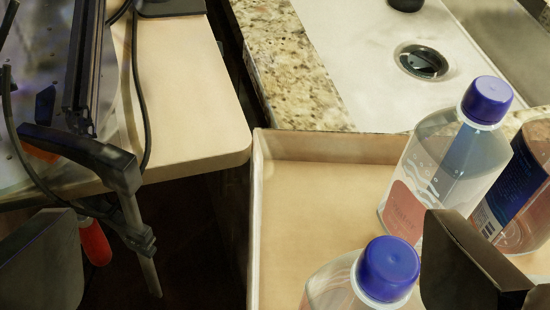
How far from the point at (49, 253) is the point at (51, 44), in centimeters? No need to be exact. Answer: 45 centimeters.
How far from the point at (385, 302) is the point at (173, 219), in centimeters? No need to be exact. Answer: 123 centimeters.
How far from the point at (124, 249) is the point at (13, 6), in centimeters? No need to be exact. Answer: 114 centimeters.
From the camera, how far is the point at (13, 6), in centimeters? No need to be exact. Answer: 30 centimeters.
Which has the larger distance to the camera, the point at (51, 44) or the point at (173, 219)? Answer: The point at (173, 219).
